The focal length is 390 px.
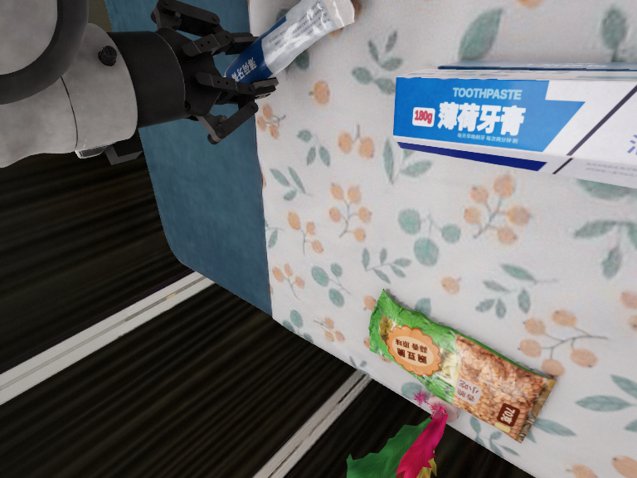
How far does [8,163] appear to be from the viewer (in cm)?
26.5

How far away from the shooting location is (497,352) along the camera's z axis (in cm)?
41.1

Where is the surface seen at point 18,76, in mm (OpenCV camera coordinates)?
(-130, -71, 168)

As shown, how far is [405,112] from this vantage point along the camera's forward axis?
274mm

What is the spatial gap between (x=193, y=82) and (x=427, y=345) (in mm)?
369

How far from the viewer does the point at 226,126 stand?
36.9 cm

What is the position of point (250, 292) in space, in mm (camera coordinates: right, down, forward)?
(-127, 100, 718)

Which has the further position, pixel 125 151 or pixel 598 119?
pixel 125 151

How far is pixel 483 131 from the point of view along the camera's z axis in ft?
0.801

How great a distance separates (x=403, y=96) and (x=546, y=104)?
90 millimetres

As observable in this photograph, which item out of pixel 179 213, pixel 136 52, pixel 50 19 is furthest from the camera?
pixel 179 213

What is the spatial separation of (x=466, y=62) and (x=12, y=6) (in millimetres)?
285

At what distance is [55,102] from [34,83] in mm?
88

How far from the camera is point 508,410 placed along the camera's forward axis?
1.341ft

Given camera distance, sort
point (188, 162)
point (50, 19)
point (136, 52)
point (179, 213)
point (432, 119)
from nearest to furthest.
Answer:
point (50, 19) < point (432, 119) < point (136, 52) < point (188, 162) < point (179, 213)

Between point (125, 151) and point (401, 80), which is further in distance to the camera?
point (125, 151)

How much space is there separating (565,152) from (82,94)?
12.22 inches

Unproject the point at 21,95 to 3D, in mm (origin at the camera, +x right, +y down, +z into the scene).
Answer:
(-142, -69, 185)

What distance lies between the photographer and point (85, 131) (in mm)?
280

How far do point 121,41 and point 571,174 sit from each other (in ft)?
1.079

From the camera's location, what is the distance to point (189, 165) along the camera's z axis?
679 millimetres

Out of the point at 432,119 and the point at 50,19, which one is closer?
the point at 50,19

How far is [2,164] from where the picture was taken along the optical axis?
0.262m
